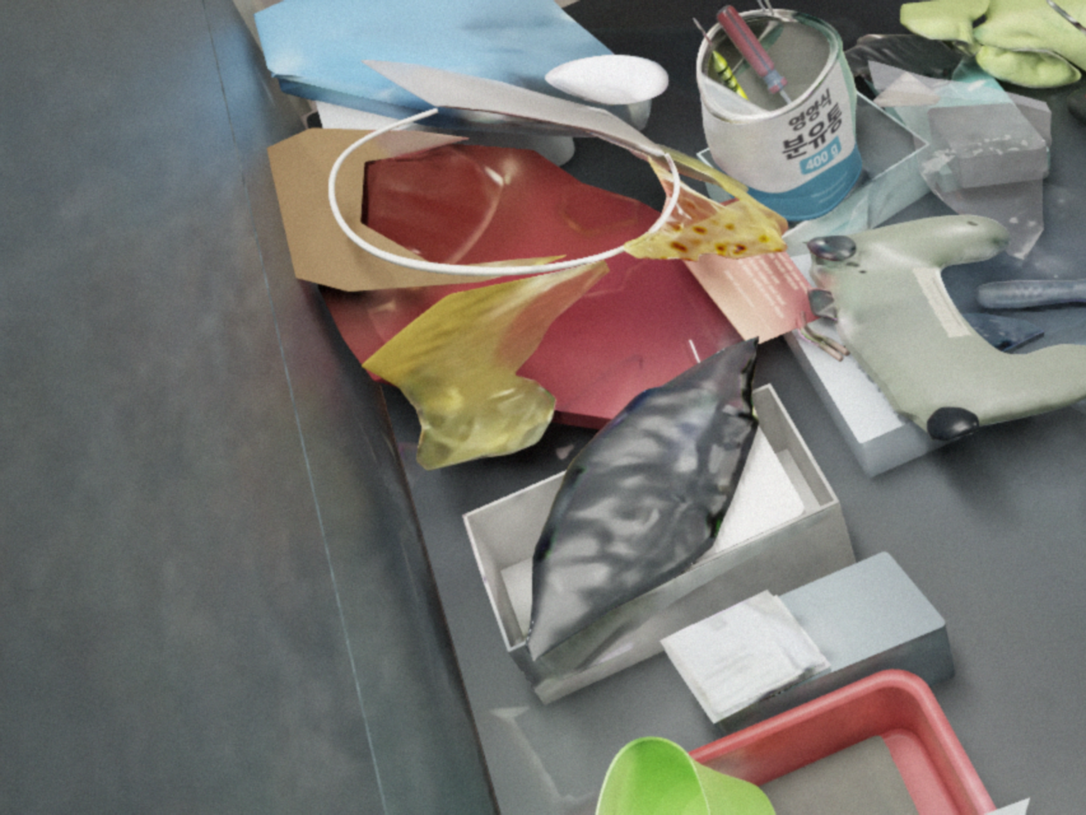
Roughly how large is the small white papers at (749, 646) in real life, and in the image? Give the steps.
Actual size ≈ 6.3 cm
Endpoints: (687, 678), (796, 624)
Size in pixels = √((796 − 687)² + (678 − 624)²) = 122 px
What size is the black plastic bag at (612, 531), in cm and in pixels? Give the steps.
Actual size ≈ 17.8 cm
Endpoints: (530, 613), (752, 392)
Size in pixels = √((752 − 530)² + (613 − 392)²) = 313 px
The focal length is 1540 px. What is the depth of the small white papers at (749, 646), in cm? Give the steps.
Distance from the camera = focal length × actual size / size in pixels = 1540 × 6.3 / 122 = 79.5 cm
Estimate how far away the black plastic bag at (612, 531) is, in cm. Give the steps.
Distance from the camera = focal length × actual size / size in pixels = 1540 × 17.8 / 313 = 87.6 cm
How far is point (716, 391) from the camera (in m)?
0.876
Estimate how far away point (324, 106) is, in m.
1.119
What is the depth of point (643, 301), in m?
0.970
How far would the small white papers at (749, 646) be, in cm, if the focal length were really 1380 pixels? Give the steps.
Distance from the camera = focal length × actual size / size in pixels = 1380 × 6.3 / 122 = 71.3 cm
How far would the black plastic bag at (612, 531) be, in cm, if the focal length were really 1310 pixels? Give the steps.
Distance from the camera = focal length × actual size / size in pixels = 1310 × 17.8 / 313 = 74.5 cm
